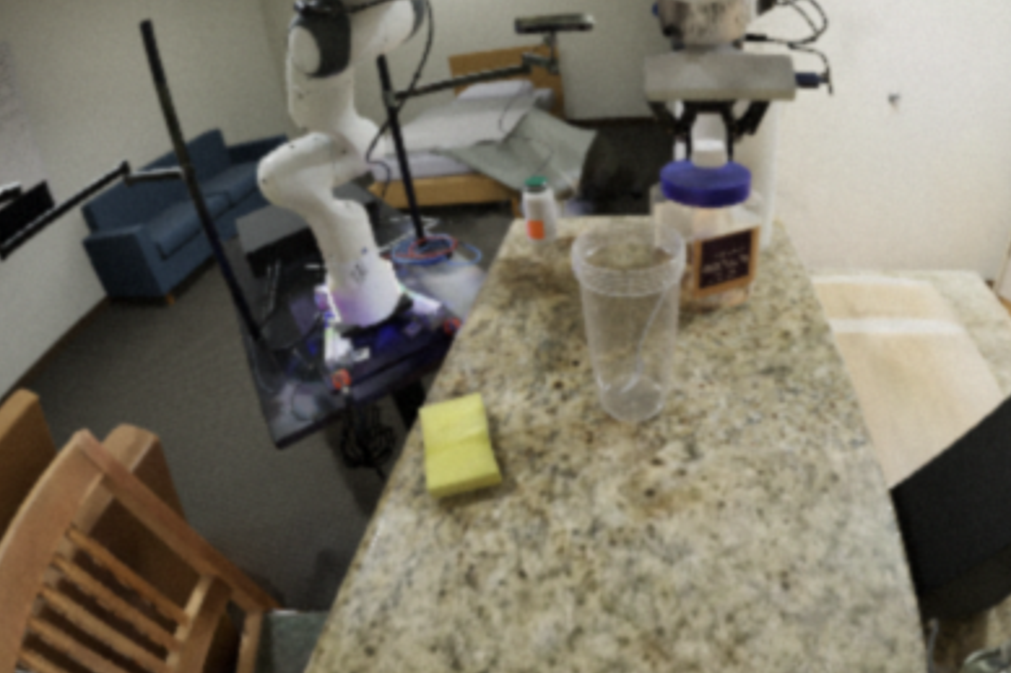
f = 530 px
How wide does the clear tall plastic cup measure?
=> 83 millimetres
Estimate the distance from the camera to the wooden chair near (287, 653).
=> 610 millimetres
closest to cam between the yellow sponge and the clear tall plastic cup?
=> the clear tall plastic cup
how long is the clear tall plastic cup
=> 201 millimetres
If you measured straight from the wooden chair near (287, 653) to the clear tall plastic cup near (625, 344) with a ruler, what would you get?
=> 696 millimetres
